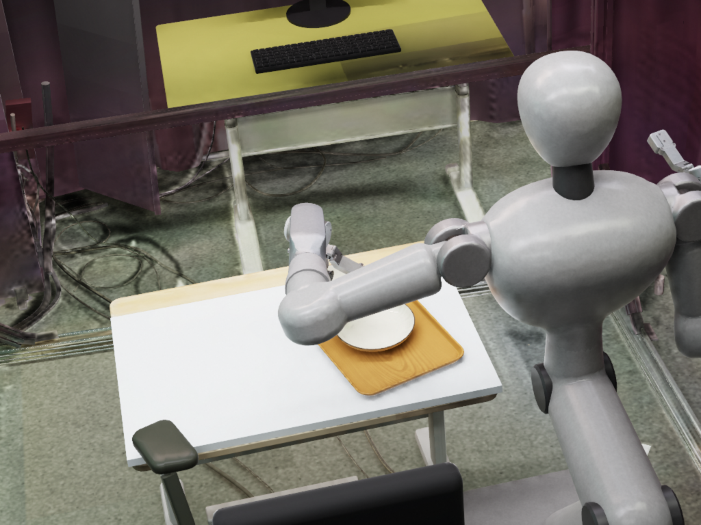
Depth to the spot at [641, 9], please. Give it in feet. Number only.
13.8
What's the depth to the spot at [545, 221]? Give it in feet. Number only.
8.8
Which is farther out, the spot at [678, 310] or the spot at [85, 426]?
spot at [85, 426]
